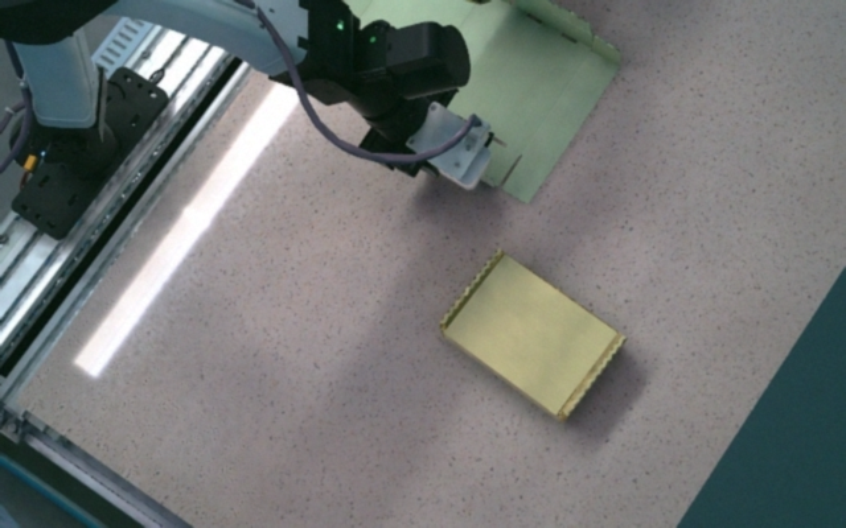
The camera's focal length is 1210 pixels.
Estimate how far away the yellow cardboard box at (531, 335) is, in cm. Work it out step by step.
True span ≈ 15.7 cm
Opposite edges: (466, 287), (594, 381)
Apparent span = √((594 − 466)² + (381 − 287)²) = 159 px
Distance from the camera = focal length × true span / apparent span = 1210 × 15.7 / 159 = 119.5 cm
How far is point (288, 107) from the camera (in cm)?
133.2
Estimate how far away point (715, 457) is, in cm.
118.4
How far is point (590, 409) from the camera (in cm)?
120.8
